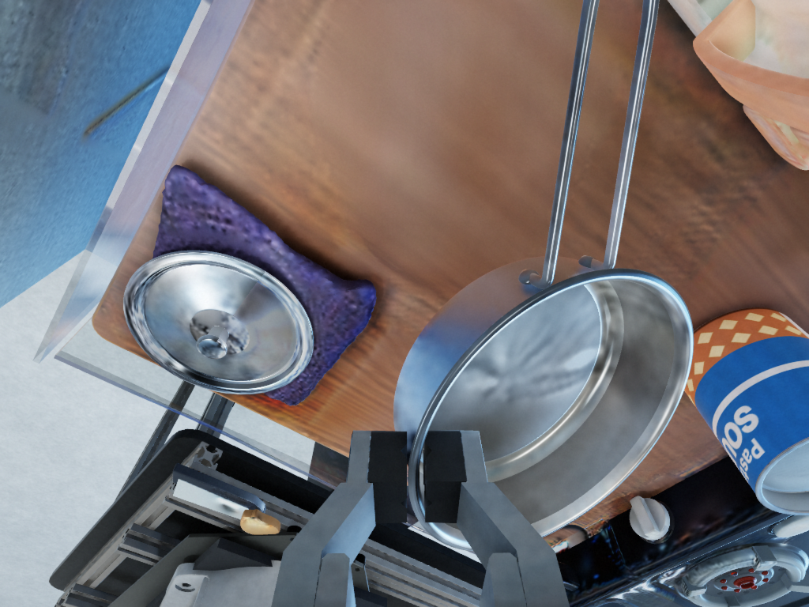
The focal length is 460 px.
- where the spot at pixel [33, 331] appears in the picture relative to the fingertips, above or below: Above
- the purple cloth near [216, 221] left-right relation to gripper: Left
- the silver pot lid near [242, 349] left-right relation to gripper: Left
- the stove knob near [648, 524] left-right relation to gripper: Right
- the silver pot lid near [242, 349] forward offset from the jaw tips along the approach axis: 10.7 centimeters
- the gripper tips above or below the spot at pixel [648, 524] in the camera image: Above
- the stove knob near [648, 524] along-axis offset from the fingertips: 9.6 centimeters
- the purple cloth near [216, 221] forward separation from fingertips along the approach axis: 11.2 centimeters
